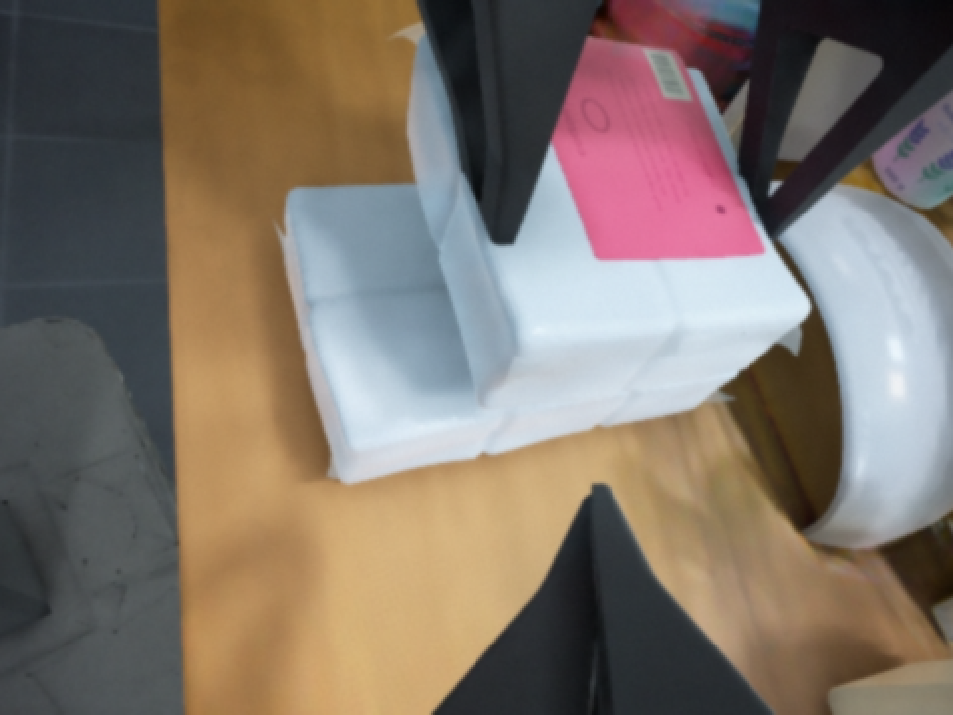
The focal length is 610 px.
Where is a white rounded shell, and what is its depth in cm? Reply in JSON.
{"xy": [950, 356], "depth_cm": 23.8}
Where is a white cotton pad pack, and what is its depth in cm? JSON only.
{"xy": [644, 283], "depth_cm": 15.1}
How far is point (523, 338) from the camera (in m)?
0.13
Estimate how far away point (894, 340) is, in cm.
22.9
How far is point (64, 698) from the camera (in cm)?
54.5
